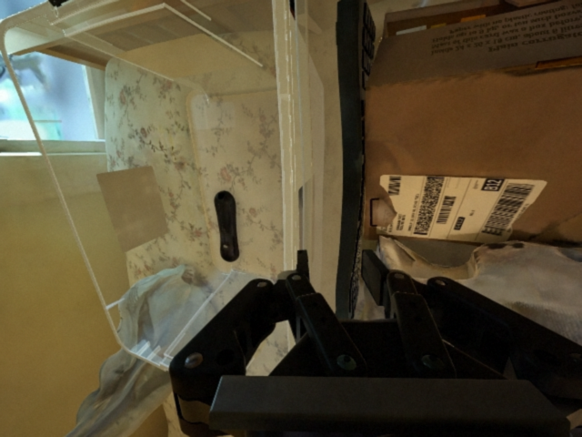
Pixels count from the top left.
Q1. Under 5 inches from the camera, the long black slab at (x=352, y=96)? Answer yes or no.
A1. No

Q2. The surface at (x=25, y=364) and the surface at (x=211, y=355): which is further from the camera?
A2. surface at (x=25, y=364)

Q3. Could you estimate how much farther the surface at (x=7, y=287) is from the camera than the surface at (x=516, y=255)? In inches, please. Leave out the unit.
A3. 16.3

